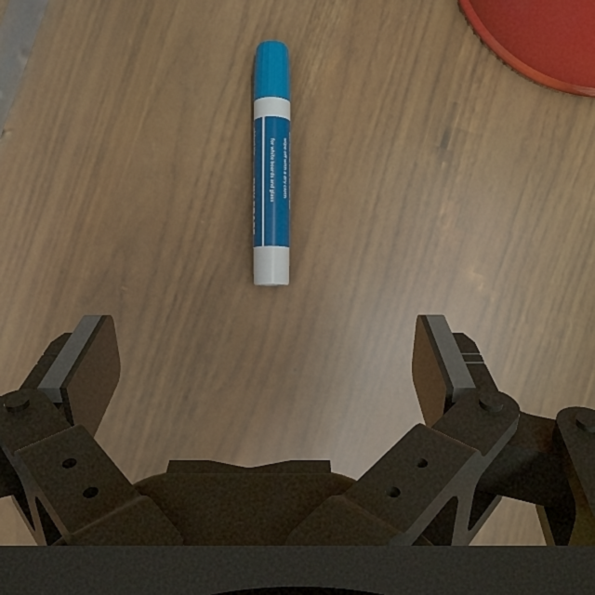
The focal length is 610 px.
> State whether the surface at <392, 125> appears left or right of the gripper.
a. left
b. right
b
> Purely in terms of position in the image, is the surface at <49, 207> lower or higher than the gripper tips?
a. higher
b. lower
a
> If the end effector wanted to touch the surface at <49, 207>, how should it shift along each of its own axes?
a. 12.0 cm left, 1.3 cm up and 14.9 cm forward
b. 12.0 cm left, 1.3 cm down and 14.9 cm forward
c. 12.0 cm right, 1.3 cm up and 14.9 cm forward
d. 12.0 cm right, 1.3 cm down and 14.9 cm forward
b
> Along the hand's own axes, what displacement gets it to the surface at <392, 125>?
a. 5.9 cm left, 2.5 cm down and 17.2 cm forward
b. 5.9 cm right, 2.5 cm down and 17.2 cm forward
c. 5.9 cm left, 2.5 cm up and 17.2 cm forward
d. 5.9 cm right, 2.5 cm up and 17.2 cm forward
d
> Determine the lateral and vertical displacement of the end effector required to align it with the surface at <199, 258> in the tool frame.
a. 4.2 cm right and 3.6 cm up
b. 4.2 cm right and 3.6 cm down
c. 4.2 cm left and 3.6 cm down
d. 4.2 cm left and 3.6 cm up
c
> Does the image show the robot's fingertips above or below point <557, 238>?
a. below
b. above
a
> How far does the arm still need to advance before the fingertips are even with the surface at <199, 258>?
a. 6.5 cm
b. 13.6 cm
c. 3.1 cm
b
